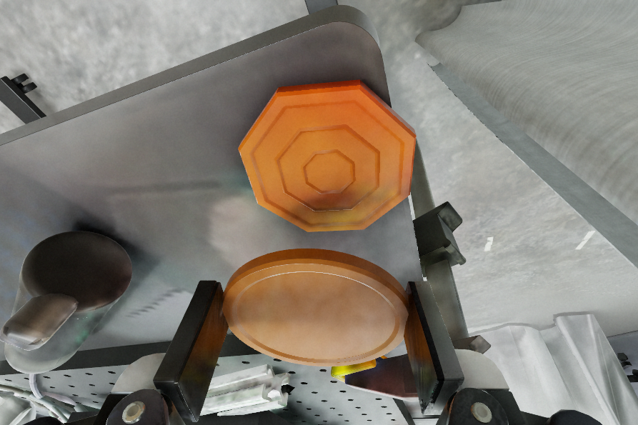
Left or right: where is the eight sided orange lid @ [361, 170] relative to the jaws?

right

